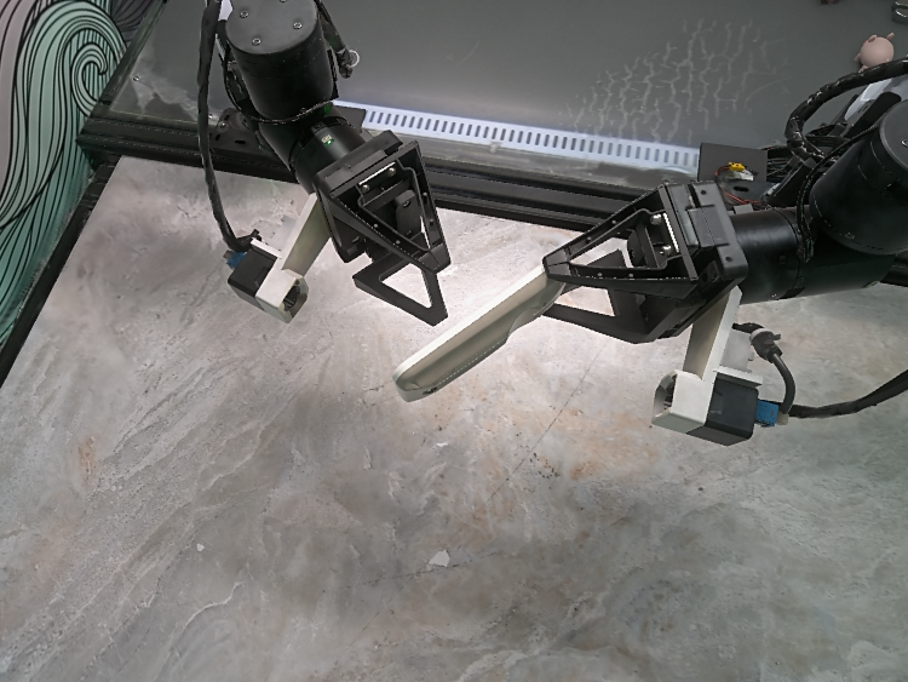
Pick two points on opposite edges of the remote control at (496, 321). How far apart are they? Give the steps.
Actual span ≈ 12.0 cm
Opposite edges: (398, 392), (555, 280)
Span in the image = √((555 − 398)² + (392 − 280)²) = 193 px
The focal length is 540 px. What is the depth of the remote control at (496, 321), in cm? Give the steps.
Distance from the camera = focal length × actual span / span in the image = 540 × 12.0 / 193 = 33.6 cm
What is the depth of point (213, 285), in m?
0.668
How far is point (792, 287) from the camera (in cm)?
33.2
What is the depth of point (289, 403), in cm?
60.2
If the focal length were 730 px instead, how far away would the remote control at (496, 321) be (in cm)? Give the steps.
Distance from the camera = focal length × actual span / span in the image = 730 × 12.0 / 193 = 45.4 cm
